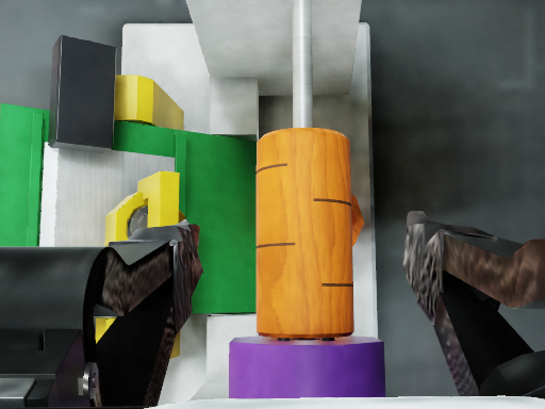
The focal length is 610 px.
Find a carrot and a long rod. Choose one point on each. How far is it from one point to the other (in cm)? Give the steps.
Carrot: at (294, 168), depth ~ 16.8 cm
Long rod: at (299, 21), depth ~ 18.5 cm
Gap in the image plane ~ 4.6 cm
Depth gap = 18.5 - 16.8 = 1.7 cm
Total distance = sqrt(gap in the image plane**2 + depth gap**2) = sqrt(4.6**2 + 1.7**2) = 4.9 cm
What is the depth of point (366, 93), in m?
0.281
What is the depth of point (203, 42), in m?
0.222
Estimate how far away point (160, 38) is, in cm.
28.5
